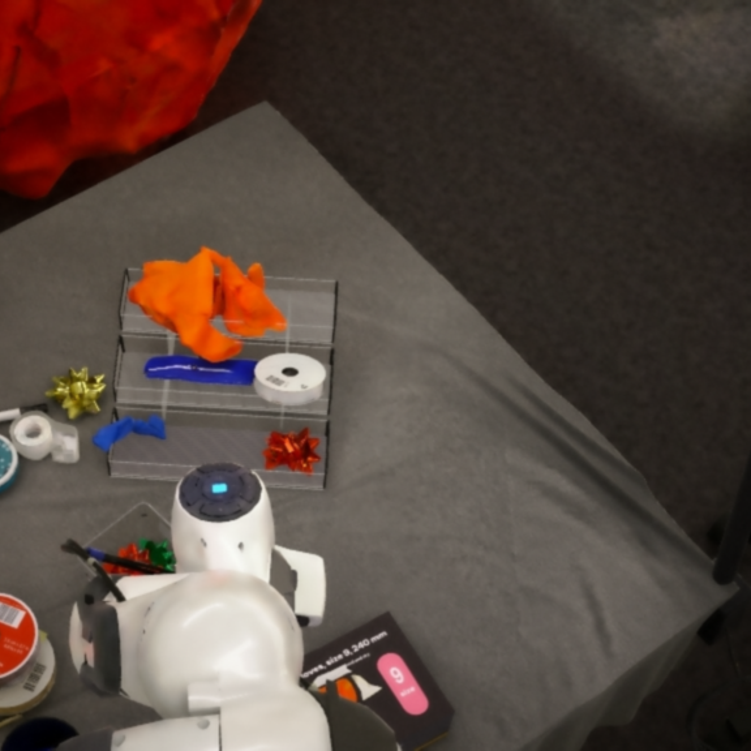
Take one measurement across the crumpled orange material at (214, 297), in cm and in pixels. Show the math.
True span ≈ 13.4 cm
Edges: (160, 323), (263, 275)
Apparent span = √((263 − 160)² + (323 − 275)²) = 114 px
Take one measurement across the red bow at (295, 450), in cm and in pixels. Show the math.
True span ≈ 5.7 cm
Edges: (264, 450), (313, 450)
Apparent span = 313 − 264 = 49 px
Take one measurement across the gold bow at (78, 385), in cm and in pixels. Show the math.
True span ≈ 5.7 cm
Edges: (67, 413), (85, 369)
Apparent span = √((85 − 67)² + (413 − 369)²) = 48 px
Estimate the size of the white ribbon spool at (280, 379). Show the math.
True span ≈ 7.9 cm
Edges: (255, 379), (324, 379)
Apparent span = 324 − 255 = 69 px
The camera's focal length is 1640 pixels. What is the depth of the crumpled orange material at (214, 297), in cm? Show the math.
Depth = focal length × true span ÷ apparent span = 1640 × 13.4 ÷ 114 = 192.8 cm
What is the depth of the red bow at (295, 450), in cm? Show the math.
Depth = focal length × true span ÷ apparent span = 1640 × 5.7 ÷ 49 = 190.8 cm
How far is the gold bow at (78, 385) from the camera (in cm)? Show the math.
Depth = focal length × true span ÷ apparent span = 1640 × 5.7 ÷ 48 = 194.8 cm
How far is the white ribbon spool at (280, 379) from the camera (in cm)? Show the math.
Depth = focal length × true span ÷ apparent span = 1640 × 7.9 ÷ 69 = 187.8 cm
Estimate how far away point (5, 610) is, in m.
1.723
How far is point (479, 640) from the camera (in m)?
1.788
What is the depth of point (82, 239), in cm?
209.9
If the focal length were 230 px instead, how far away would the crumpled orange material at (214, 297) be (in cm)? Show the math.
Depth = focal length × true span ÷ apparent span = 230 × 13.4 ÷ 114 = 27.0 cm
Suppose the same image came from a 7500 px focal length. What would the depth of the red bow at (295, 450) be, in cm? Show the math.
Depth = focal length × true span ÷ apparent span = 7500 × 5.7 ÷ 49 = 872.4 cm
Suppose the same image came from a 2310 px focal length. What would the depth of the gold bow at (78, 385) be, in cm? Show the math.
Depth = focal length × true span ÷ apparent span = 2310 × 5.7 ÷ 48 = 274.3 cm
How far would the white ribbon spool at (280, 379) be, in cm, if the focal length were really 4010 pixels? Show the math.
Depth = focal length × true span ÷ apparent span = 4010 × 7.9 ÷ 69 = 459.1 cm
